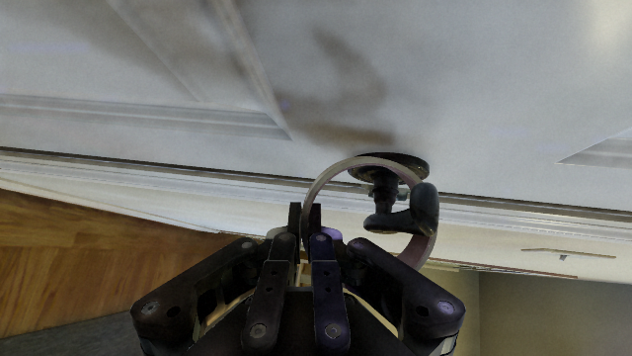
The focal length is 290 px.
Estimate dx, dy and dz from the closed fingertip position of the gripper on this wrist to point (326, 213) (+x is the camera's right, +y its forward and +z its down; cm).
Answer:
(2.5, 30.5, 3.7)

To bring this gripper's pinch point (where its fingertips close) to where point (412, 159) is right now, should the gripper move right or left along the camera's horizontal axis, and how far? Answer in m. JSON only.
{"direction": "right", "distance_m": 0.075}

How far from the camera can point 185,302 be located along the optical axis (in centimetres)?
11.1

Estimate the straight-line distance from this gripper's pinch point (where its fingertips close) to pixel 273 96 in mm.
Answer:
81

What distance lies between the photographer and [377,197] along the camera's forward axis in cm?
22.3

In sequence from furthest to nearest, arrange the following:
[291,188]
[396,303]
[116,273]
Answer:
[116,273] > [291,188] > [396,303]

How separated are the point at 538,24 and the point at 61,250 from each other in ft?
4.006

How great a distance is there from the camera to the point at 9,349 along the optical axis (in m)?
0.779

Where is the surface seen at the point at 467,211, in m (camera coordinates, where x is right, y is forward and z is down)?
(0.160, 0.301, 0.035)

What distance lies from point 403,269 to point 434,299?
1.8cm

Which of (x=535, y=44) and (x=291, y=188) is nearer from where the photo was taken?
(x=535, y=44)

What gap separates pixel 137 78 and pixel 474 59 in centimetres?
16.1

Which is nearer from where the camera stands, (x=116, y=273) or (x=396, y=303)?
(x=396, y=303)

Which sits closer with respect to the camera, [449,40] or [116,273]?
[449,40]

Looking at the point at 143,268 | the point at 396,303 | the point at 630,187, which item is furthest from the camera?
the point at 143,268

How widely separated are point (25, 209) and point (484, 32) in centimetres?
111.1

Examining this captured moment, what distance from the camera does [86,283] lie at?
0.999 metres

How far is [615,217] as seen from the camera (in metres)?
0.274

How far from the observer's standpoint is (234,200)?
494mm

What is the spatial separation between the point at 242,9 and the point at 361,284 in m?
0.134

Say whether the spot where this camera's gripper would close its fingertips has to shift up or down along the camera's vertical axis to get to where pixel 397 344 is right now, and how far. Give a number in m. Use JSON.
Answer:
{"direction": "down", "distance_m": 0.032}

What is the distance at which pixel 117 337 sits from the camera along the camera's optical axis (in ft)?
3.785

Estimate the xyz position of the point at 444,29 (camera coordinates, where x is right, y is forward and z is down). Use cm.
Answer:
(4.3, 9.5, -4.9)

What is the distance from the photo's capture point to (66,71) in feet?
0.511

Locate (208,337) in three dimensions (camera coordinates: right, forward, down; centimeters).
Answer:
(-3.8, 10.1, 5.6)

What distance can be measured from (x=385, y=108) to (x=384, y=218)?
0.078 metres

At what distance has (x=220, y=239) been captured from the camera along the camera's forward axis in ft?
6.630
